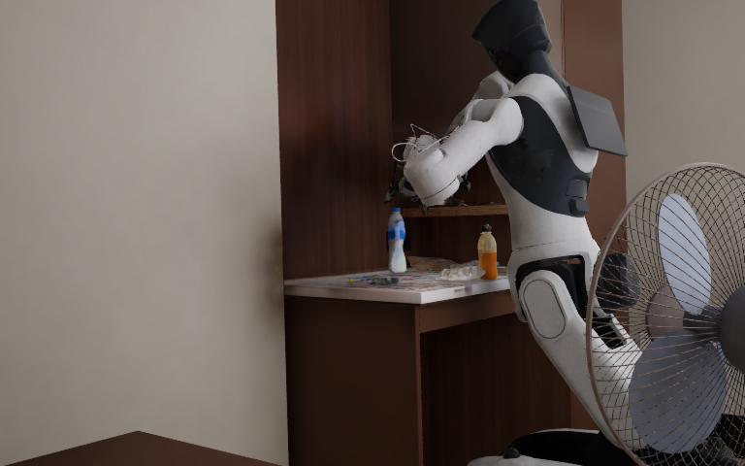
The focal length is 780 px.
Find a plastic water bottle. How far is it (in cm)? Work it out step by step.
Pixel: (395, 235)
Endpoints: (396, 211), (397, 272)
Apparent size = √((397 − 396)² + (272 − 211)²) = 61 px
Actual size ≈ 21.8 cm
Depth = focal length × actual size ÷ apparent size = 780 × 21.8 ÷ 61 = 278.8 cm
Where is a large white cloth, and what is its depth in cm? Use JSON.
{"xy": [447, 276], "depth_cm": 240.0}
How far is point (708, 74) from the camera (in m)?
3.479
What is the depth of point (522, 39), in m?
2.162
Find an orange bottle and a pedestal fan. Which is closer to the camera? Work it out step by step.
Orange bottle: pixel (490, 265), depth ≈ 238.4 cm
Pedestal fan: pixel (680, 347), depth ≈ 94.7 cm
Comparison: 94.7 < 238.4
Answer: pedestal fan
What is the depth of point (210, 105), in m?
2.145
